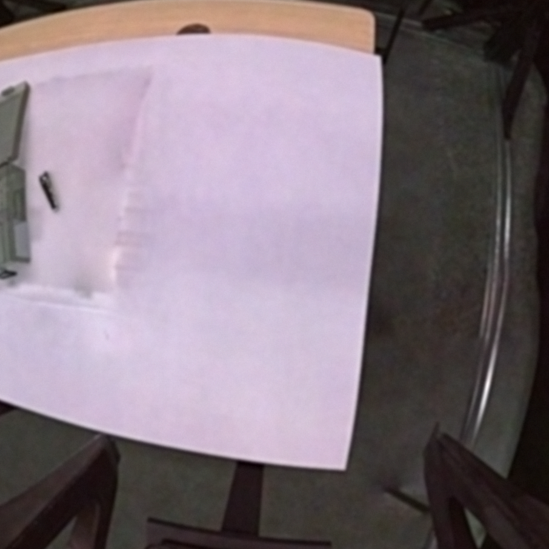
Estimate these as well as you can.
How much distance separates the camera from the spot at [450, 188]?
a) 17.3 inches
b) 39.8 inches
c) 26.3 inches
b
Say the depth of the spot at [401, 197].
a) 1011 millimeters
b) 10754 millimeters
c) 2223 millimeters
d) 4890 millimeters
a
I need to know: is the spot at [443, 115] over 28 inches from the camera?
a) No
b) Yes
b
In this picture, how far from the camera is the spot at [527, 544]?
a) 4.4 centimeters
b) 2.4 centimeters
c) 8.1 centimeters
a
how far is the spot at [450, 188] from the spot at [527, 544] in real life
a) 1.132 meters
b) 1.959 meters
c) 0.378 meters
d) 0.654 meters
a
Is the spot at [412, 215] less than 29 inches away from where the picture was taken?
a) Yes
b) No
b
